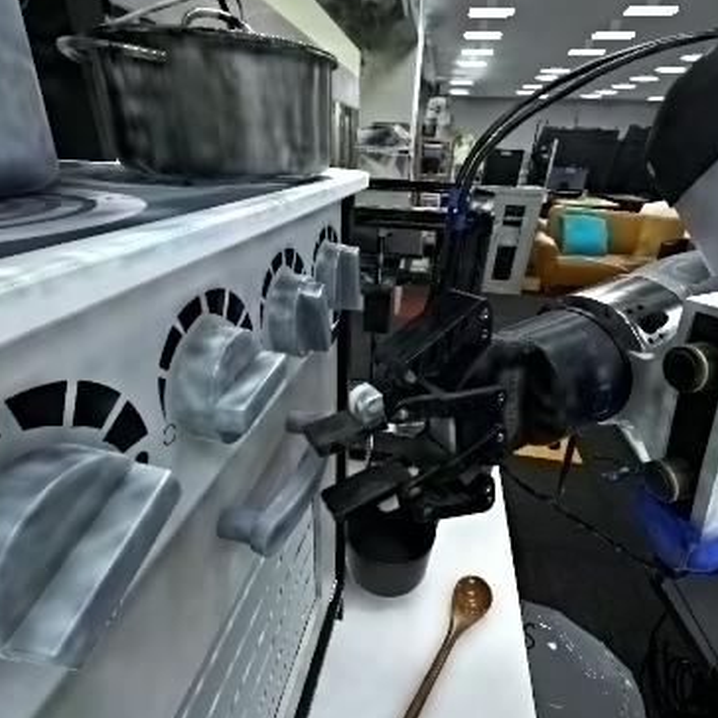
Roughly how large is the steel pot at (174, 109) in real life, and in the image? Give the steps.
Actual size ≈ 10.4 cm
Edge pixels: (98, 98), (331, 116)
Size in pixels = √((331 − 98)² + (116 − 98)²) = 234 px
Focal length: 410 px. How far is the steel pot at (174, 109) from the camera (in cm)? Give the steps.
Depth = focal length × actual size ÷ size in pixels = 410 × 10.4 ÷ 234 = 18.2 cm
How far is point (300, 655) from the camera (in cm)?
37.8
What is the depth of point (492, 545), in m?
0.644
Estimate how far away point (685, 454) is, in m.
0.202
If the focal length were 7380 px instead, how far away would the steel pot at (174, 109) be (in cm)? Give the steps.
Depth = focal length × actual size ÷ size in pixels = 7380 × 10.4 ÷ 234 = 328.0 cm
